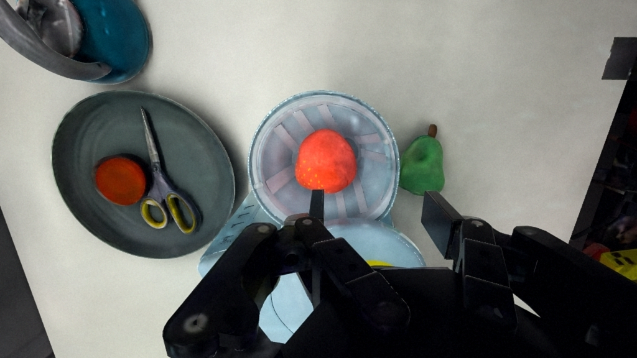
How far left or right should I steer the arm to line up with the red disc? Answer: Roughly 12.8 inches to the left.
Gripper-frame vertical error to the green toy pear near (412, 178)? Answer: Move 1.9 inches down.
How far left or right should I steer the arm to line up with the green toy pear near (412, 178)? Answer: Roughly 3.2 inches to the right.
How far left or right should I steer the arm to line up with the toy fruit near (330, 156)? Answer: Roughly 1.0 inches to the left.
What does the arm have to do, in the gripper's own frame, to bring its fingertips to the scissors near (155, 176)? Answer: You'd move 10.8 inches to the left, 2.6 inches down and 8.8 inches forward.
